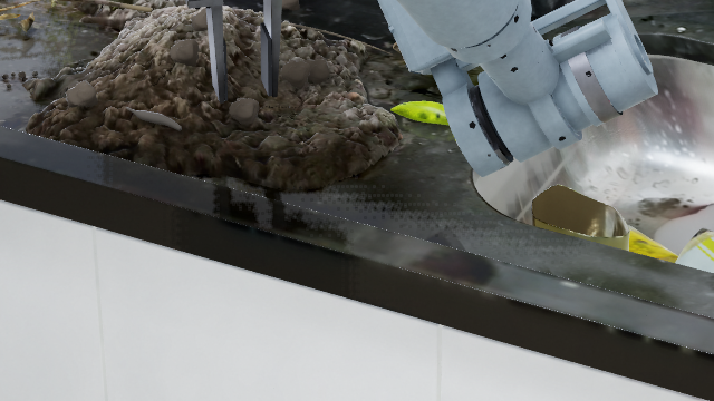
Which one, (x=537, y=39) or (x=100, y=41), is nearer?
(x=537, y=39)

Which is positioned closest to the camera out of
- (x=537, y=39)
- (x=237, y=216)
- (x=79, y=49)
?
(x=537, y=39)

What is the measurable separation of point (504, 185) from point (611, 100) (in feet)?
1.022

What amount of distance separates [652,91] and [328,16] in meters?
0.501

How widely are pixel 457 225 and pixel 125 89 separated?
0.306 metres

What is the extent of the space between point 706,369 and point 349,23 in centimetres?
56.7

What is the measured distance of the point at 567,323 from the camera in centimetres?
169.1

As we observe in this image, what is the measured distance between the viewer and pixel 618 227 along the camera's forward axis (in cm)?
187.8

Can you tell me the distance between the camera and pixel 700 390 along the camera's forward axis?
1667 mm

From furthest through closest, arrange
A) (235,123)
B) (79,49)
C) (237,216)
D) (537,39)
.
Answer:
(79,49) > (235,123) > (237,216) > (537,39)

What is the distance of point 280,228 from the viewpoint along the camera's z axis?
5.839 feet

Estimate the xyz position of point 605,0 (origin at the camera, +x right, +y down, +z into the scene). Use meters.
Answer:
(0.172, -0.139, 1.670)

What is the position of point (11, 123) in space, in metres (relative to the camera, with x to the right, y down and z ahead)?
(-0.279, -0.063, 1.950)

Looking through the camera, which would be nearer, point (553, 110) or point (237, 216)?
point (553, 110)

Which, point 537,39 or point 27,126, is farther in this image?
point 27,126

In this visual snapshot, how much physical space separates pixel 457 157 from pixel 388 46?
18.9cm

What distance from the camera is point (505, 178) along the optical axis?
196.4cm

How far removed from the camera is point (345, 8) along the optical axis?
211.3cm

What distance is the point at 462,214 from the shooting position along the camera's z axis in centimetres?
183.3

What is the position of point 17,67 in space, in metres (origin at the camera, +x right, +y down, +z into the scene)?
(-0.286, -0.112, 2.027)

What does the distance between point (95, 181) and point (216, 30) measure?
0.149 metres

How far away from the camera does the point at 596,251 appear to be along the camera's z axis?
5.872 feet

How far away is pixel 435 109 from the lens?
1937 millimetres
